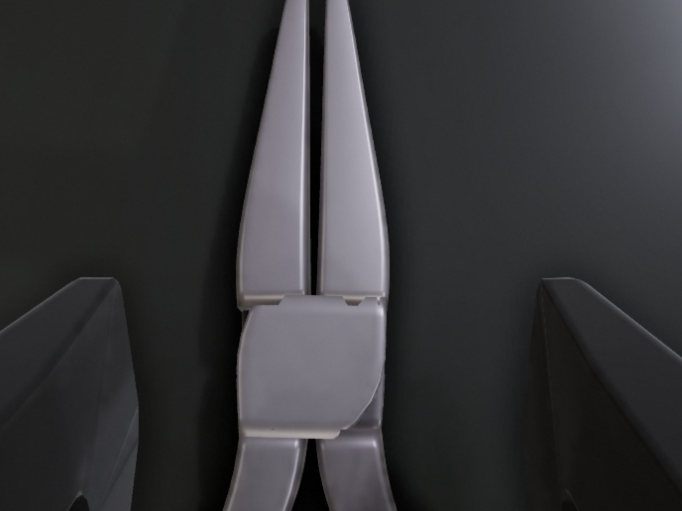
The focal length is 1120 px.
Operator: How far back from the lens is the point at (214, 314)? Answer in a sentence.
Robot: It's about 4.1 inches away.
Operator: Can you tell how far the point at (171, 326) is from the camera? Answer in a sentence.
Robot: That's 4.1 inches.
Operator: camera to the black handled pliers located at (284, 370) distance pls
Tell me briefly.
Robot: Estimated at 3.7 inches.
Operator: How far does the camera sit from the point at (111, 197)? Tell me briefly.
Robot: Around 4.2 inches.
